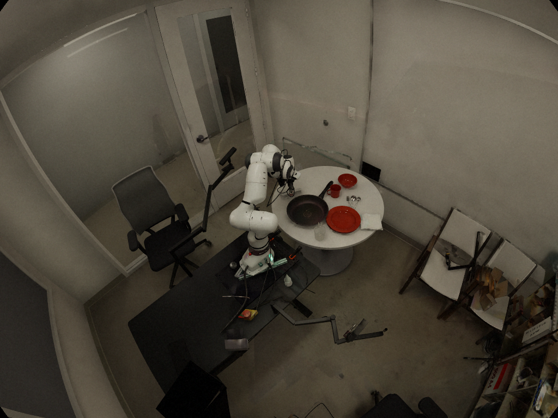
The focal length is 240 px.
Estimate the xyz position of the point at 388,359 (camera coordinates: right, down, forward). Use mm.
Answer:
(917, 1259, 1540)

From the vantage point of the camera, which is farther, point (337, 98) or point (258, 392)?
point (337, 98)

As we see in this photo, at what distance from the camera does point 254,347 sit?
1771 mm

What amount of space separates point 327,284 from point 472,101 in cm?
195.5

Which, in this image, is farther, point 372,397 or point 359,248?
point 359,248

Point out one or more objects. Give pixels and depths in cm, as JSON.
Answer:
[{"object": "brown box", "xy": [496, 272], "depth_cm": 125.9}, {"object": "office chair", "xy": [138, 207], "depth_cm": 189.9}, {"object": "dark pan", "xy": [315, 211], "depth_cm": 178.7}, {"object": "red plate", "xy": [337, 221], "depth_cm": 168.6}]

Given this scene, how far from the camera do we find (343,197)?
1.865 meters

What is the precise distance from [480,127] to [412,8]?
3.013 ft

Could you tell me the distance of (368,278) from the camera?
2.102 meters

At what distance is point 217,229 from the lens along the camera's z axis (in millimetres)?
2735

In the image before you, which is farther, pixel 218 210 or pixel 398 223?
pixel 218 210

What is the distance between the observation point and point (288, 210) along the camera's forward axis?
177.2 cm

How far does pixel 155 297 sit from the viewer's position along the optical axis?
2.160m

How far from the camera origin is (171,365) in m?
1.029

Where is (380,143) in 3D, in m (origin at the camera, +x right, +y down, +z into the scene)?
(0.897, -0.582, 1.905)

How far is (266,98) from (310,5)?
4.268 ft

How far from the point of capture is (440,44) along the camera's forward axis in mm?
1007

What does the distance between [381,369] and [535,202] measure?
1788mm
